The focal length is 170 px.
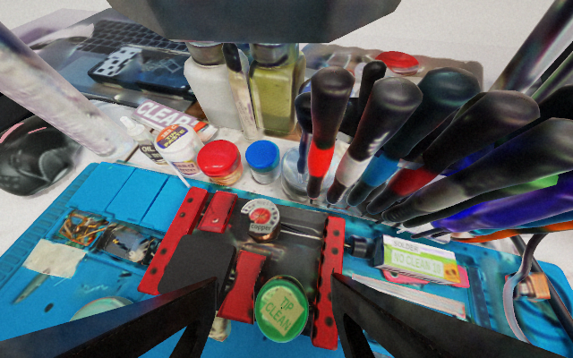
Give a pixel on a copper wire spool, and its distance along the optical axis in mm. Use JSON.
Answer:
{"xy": [267, 229], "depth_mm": 112}

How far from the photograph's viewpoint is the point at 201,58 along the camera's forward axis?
0.496ft

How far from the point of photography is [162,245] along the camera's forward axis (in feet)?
0.41

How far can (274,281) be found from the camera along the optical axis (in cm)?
9.8

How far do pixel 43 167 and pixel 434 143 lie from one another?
0.32m

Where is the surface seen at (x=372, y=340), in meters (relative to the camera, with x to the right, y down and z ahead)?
(0.057, 0.107, 0.114)

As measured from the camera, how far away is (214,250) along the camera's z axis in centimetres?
12.4

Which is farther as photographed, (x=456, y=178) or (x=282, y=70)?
(x=282, y=70)

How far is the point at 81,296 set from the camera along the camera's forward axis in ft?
0.43

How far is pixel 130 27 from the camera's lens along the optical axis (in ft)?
1.11

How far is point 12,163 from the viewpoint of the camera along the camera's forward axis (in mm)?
159

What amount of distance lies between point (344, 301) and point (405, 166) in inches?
2.57

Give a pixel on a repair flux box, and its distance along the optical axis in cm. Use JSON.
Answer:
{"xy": [401, 263], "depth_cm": 11.9}

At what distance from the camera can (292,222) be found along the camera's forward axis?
0.14 meters

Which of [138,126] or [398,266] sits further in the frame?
[138,126]

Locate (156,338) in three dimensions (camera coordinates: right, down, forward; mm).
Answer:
(-33, 41, 44)

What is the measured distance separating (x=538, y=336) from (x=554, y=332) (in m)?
0.01

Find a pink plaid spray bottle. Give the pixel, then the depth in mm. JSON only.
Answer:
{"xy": [47, 97], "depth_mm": 135}

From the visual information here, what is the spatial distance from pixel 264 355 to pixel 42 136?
29.0 centimetres

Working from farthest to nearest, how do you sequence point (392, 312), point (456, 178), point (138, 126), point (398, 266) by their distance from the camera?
point (138, 126), point (398, 266), point (456, 178), point (392, 312)
